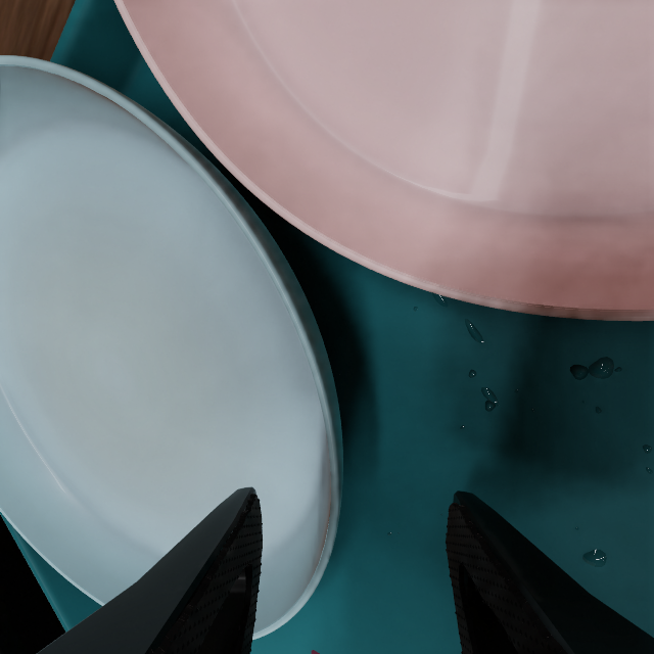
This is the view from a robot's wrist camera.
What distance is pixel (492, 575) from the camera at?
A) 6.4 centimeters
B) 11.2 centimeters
A

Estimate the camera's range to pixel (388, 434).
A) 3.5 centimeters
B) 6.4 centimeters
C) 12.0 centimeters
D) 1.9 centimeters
C

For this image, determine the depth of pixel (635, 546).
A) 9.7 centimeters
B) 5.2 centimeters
A

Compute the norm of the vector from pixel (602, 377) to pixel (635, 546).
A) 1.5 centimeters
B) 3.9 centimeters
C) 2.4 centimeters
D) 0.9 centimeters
B

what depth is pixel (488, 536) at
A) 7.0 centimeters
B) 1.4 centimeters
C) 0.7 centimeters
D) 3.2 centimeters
A

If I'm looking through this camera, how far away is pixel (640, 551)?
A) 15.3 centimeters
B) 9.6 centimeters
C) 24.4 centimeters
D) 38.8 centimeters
B

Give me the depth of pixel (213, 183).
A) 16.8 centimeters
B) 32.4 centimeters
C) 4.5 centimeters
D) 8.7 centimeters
D

